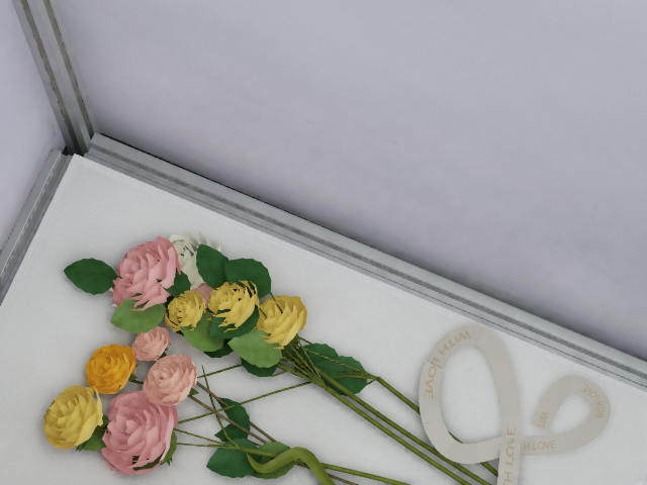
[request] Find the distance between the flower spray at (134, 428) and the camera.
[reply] 8.6 feet.
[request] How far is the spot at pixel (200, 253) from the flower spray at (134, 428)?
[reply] 0.7 feet.
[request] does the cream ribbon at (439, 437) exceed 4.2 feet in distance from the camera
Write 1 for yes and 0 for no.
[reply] 1
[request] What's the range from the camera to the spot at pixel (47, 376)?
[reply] 8.8 feet.
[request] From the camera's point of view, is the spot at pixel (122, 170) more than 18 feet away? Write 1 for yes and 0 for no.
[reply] 0
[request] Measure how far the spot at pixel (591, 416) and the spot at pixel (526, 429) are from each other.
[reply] 0.2 feet.
